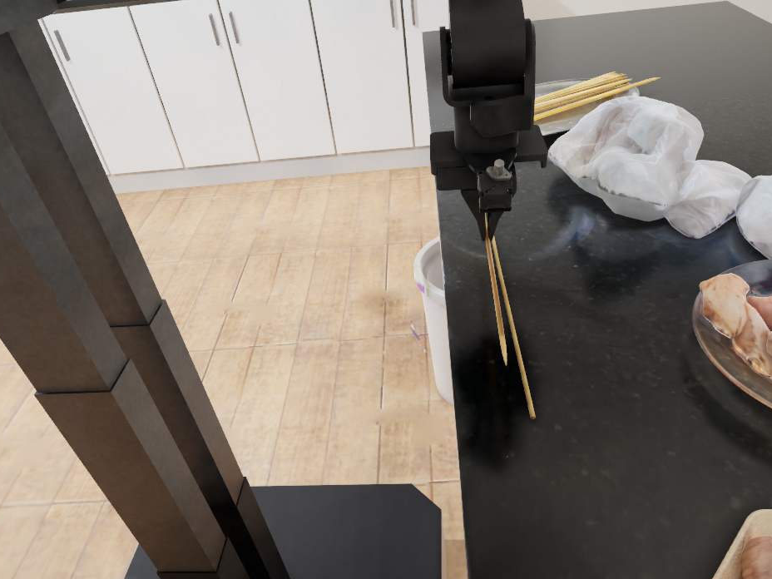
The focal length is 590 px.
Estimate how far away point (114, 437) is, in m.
0.58
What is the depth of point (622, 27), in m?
1.36
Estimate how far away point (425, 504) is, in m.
1.19
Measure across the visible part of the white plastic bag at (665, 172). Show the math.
Physical span ≈ 22.8 cm
Edges: (586, 114), (729, 219)
Span in pixels = sqrt((729 - 586)^2 + (219 - 114)^2) = 177 px
